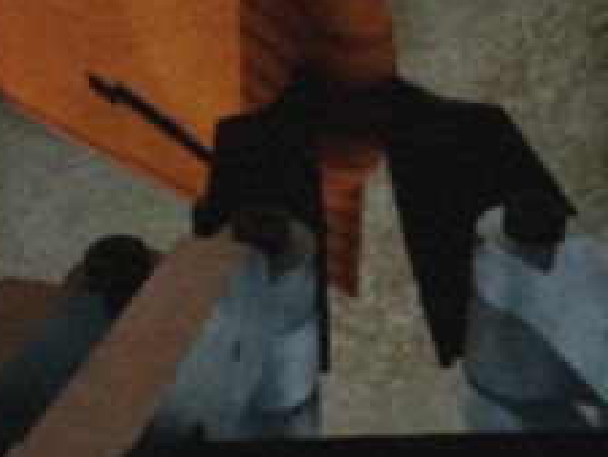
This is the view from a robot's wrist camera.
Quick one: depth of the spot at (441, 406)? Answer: Depth: 19.3 inches.
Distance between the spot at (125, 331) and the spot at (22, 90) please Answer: About 8.3 inches.
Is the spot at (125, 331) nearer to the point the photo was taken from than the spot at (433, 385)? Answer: yes
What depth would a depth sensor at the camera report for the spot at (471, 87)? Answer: Roughly 13.4 inches from the viewpoint.
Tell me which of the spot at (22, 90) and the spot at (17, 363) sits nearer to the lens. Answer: Should be the spot at (17, 363).
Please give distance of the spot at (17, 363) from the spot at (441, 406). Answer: My estimate is 18.4 inches.
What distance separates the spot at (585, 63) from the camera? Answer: 13.9 inches.
